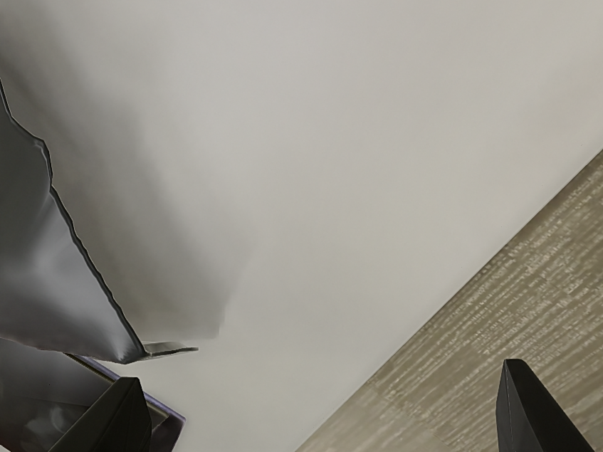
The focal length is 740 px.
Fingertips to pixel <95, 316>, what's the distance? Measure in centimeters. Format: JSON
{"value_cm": 19.0}

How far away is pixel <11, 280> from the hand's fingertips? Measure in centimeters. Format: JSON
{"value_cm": 21.3}

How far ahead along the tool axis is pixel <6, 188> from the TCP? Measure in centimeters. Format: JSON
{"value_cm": 13.6}

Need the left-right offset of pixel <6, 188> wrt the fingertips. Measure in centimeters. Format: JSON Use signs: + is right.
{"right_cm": -12.3}

